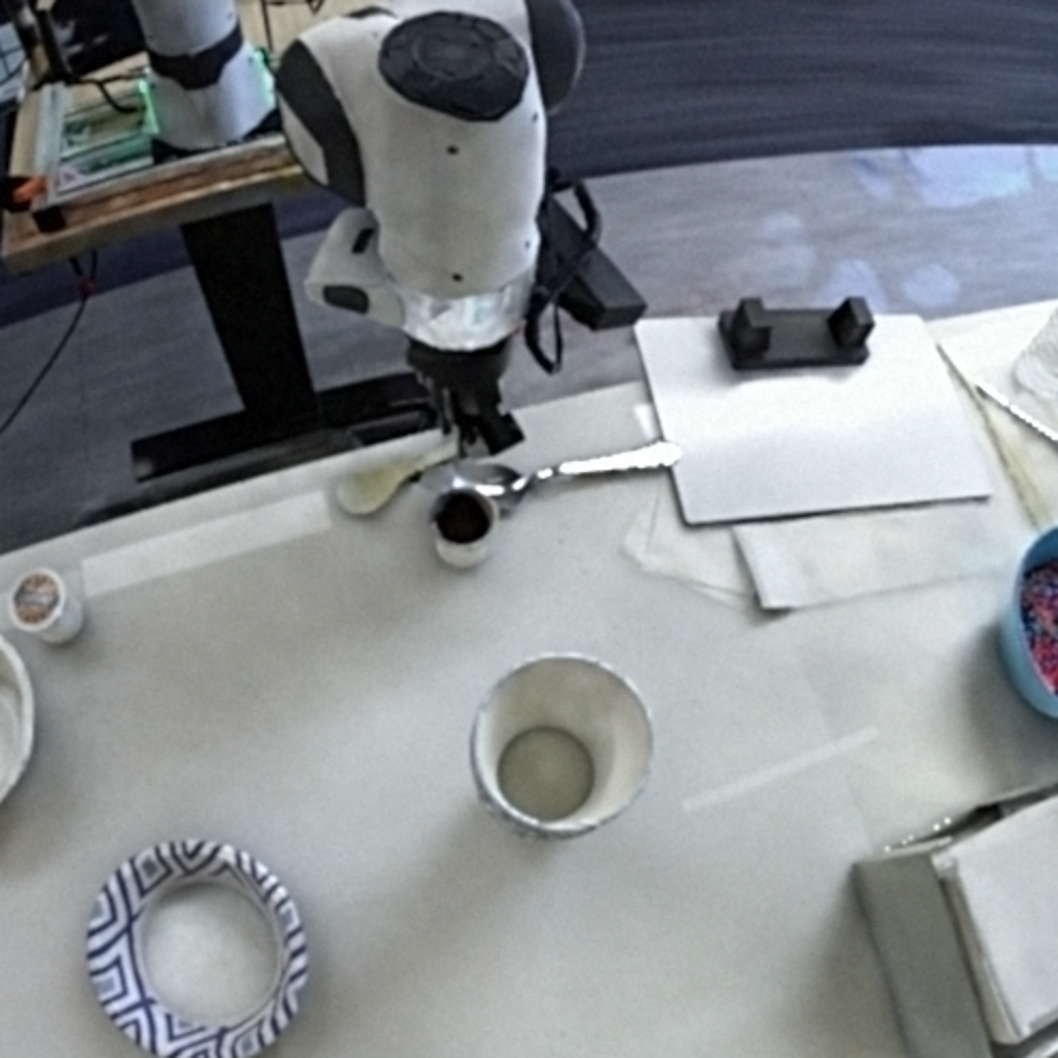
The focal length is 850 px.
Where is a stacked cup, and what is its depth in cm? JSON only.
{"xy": [539, 732], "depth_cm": 50.9}
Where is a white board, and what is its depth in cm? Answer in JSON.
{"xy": [773, 471], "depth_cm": 66.1}
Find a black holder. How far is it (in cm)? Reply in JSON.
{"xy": [752, 333], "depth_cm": 66.6}
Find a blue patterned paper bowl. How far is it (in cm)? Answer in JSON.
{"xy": [192, 990], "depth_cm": 50.6}
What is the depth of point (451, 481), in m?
0.603
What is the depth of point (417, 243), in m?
0.398
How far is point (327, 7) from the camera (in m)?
1.128
